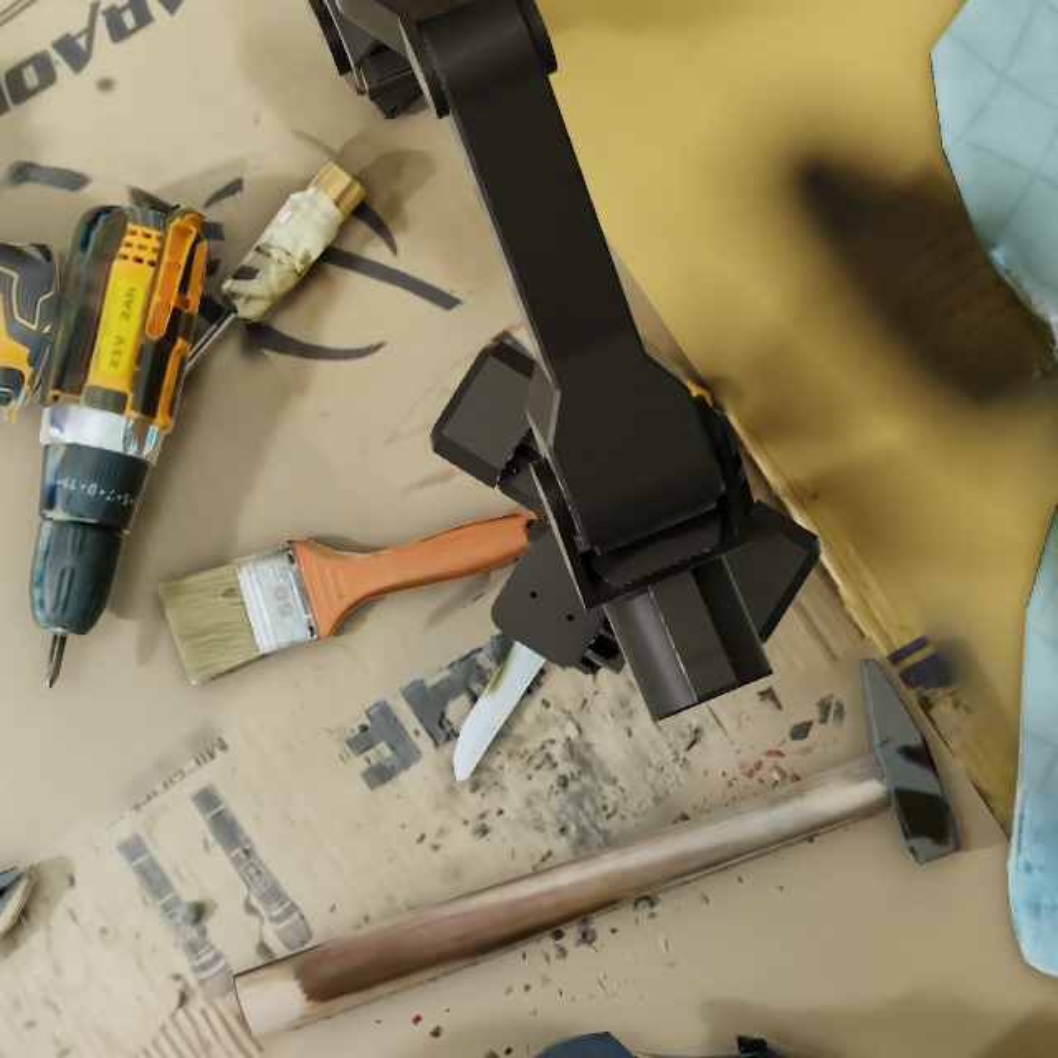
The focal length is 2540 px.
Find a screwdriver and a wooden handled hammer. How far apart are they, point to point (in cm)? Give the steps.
Screwdriver: at (286, 266), depth ≈ 131.1 cm
Wooden handled hammer: at (619, 875), depth ≈ 127.5 cm
Gap in the image plane ≈ 35.4 cm
Depth gap = 131.1 − 127.5 = 3.6 cm
Straight-line distance = √(gap in the image plane² + depth gap²) = √(35.4² + 3.6²) = 35.6 cm
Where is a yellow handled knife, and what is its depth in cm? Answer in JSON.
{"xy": [518, 670], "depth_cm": 130.6}
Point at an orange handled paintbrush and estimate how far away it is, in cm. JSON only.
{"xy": [300, 602], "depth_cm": 130.3}
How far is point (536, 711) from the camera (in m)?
1.311
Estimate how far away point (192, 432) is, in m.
1.328
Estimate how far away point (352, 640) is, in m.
1.315
